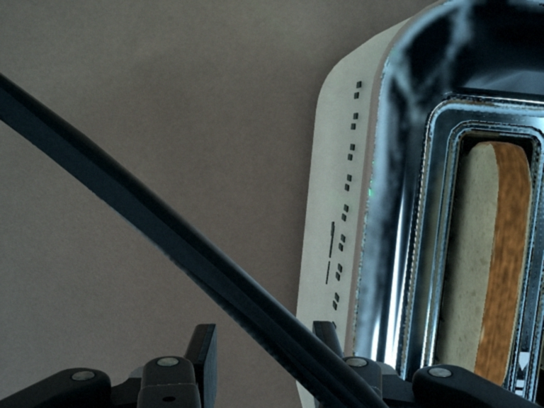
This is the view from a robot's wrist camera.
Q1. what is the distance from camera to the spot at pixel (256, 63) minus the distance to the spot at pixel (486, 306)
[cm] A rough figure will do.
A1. Looks like 19 centimetres.

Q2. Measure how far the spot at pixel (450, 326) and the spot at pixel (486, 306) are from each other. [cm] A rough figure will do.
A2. My estimate is 3 centimetres.

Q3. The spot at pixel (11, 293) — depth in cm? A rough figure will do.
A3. Maybe 43 centimetres.

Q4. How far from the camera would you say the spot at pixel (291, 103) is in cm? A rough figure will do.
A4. Approximately 42 centimetres.

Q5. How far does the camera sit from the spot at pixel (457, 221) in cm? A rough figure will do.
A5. About 26 centimetres from the camera.

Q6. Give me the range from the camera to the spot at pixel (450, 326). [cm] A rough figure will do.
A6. 26 centimetres from the camera.

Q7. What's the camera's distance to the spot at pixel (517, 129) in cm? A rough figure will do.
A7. It's about 25 centimetres away.

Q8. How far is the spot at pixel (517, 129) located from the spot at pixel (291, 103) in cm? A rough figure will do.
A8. My estimate is 19 centimetres.

